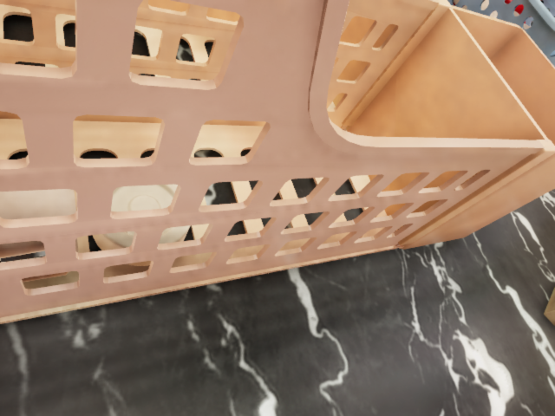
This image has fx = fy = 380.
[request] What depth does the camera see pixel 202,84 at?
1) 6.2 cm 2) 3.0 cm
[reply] 1
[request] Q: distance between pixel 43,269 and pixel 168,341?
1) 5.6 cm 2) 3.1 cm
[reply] 1
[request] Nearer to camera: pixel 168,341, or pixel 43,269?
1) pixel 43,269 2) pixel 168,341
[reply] 1
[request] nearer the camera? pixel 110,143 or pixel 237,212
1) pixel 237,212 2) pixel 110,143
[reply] 1
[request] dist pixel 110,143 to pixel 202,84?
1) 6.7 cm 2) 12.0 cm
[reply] 2
